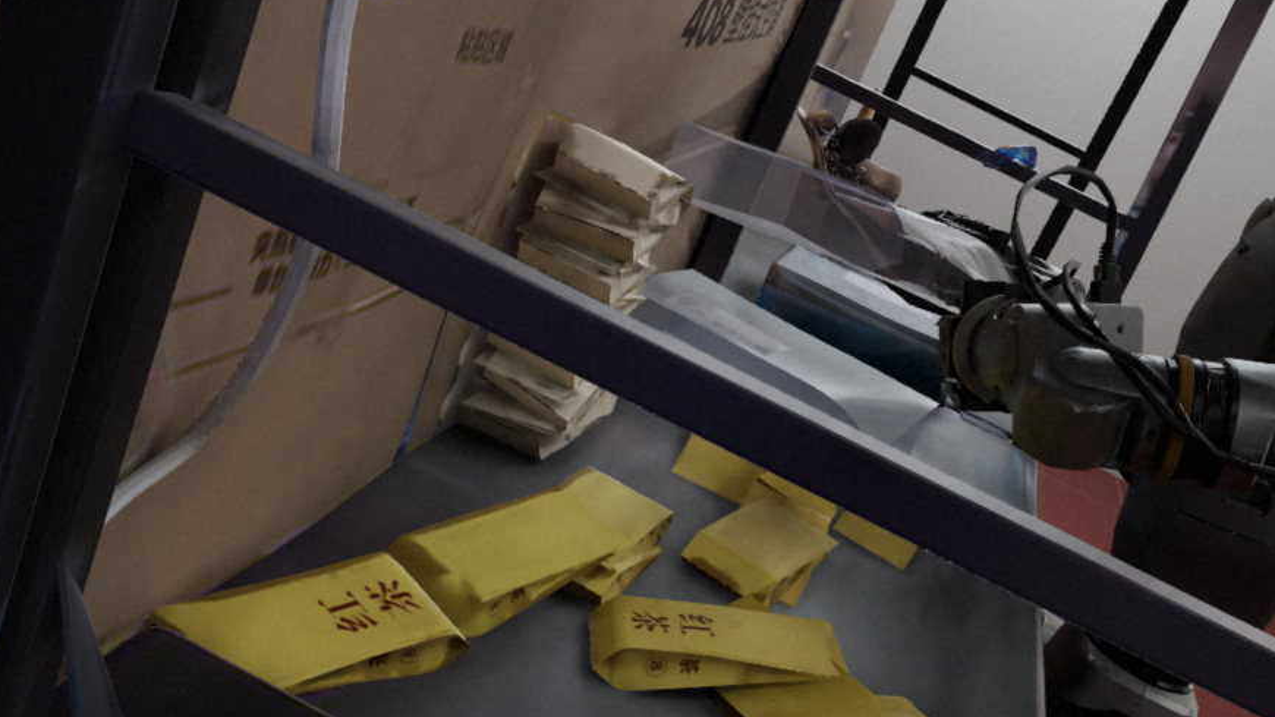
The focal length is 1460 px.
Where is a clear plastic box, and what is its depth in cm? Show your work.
Position in the image: (734, 195)
Opposite edges: (826, 254), (856, 183)
Apparent size = √((856 − 826)² + (254 − 183)²) = 77 px
Real size ≈ 5.3 cm
Distance = focal length × real size ÷ apparent size = 1460 × 5.3 ÷ 77 = 100.5 cm
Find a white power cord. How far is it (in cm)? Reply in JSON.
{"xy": [330, 113], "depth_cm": 40.9}
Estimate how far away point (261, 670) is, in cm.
57.2
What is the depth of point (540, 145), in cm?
80.0
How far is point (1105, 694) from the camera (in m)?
1.097
